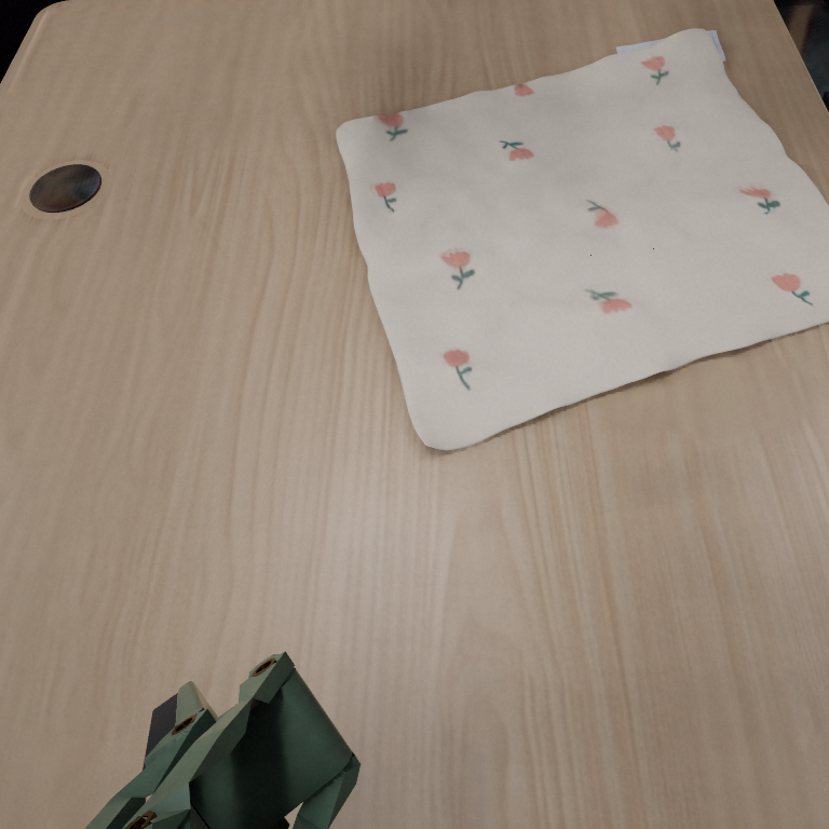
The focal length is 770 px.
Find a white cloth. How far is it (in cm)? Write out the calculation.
Position in the image: (624, 222)
Edges: (372, 296), (785, 155)
Span in pixels = sqrt((785 - 372)^2 + (296 - 155)^2) = 436 px
Real span ≈ 27.6 cm
Depth = focal length * real span / span in pixels = 770 * 27.6 / 436 = 48.7 cm
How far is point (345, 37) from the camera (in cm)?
59.8
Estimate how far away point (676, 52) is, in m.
0.548
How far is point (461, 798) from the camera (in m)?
0.294
